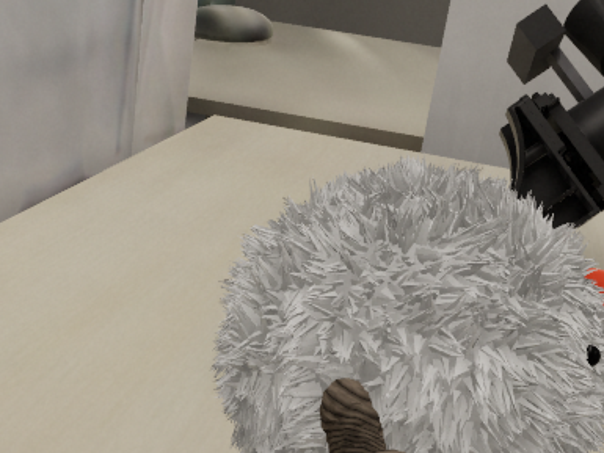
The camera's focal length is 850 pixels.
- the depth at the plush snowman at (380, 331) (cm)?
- I'd estimate 18.9 cm.
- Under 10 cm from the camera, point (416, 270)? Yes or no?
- No.
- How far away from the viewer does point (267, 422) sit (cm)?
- That's 20.3 cm.
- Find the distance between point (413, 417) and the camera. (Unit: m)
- Somewhere near 0.186 m.
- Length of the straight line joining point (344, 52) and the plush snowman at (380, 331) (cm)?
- About 178.9 cm apart.
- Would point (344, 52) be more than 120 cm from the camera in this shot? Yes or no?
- Yes.
